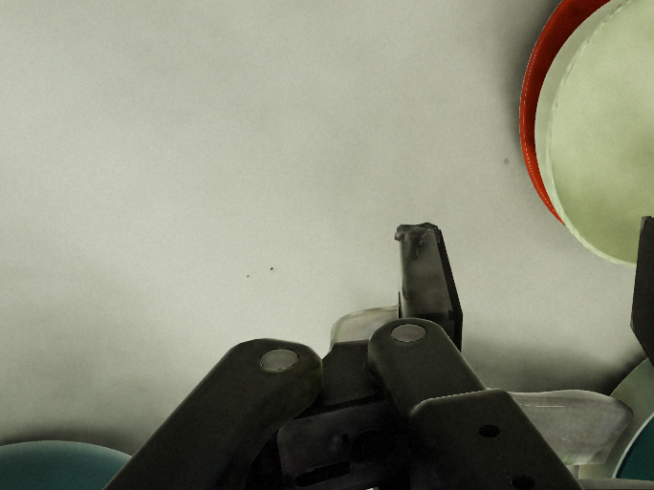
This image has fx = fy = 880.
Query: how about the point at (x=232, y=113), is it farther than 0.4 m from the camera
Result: Nope
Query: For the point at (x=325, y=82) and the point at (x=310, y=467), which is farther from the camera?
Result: The point at (x=325, y=82)
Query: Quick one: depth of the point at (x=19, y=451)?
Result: Around 0.249 m
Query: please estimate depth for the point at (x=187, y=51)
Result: Around 0.235 m
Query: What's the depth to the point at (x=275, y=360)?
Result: Around 0.121 m
